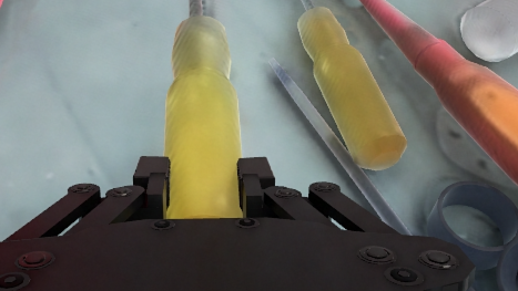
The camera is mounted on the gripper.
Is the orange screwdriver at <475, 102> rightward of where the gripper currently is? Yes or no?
yes
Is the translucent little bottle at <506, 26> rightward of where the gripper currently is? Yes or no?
yes
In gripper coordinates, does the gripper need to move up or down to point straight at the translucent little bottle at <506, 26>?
It's up in the gripper's frame.
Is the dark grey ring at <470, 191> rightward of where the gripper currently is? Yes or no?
yes
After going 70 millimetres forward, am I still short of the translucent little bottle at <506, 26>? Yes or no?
yes
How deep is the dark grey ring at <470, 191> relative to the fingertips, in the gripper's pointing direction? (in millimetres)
I'd say 55 millimetres.
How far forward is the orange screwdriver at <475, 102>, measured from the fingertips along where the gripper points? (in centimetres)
That'd be 6.7 centimetres.
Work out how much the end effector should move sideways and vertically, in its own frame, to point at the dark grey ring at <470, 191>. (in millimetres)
It's 102 millimetres to the right and 27 millimetres down.
